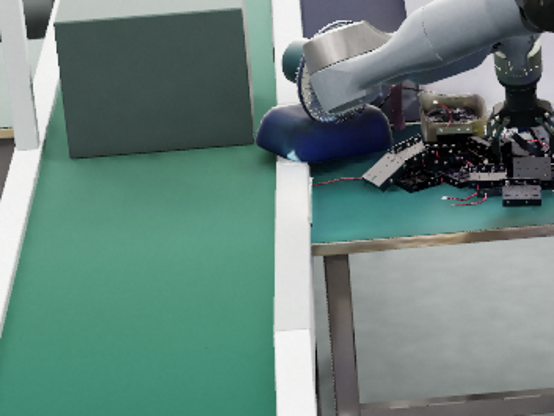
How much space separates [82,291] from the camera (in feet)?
11.20

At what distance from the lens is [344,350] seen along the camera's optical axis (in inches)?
141.90

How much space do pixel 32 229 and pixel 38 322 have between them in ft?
1.24

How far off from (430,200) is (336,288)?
23.2 cm

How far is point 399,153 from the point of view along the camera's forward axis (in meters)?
3.79

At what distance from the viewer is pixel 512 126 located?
11.499ft

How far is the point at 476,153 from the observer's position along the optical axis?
373.8 cm

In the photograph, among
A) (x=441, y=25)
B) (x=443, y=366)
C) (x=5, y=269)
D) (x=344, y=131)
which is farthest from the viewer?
(x=443, y=366)

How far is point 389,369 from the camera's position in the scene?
4.73 meters

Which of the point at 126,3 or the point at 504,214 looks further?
the point at 126,3

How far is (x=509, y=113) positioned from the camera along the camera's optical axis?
11.440 feet

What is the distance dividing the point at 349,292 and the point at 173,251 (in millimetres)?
291

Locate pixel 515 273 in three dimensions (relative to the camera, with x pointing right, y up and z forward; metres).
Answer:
(0.554, -0.153, 5.139)

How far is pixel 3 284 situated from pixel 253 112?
0.82m

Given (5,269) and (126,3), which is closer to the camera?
(5,269)

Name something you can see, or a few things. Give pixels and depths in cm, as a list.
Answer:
- dark grey box [126, 77]: 390.8 cm
- piled battery holder [407, 179]: 374.7 cm
- black battery holder [518, 192]: 362.4 cm

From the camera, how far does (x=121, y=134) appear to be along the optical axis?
3.95 metres

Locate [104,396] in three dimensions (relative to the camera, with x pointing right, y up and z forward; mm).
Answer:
(-238, -260, 3069)
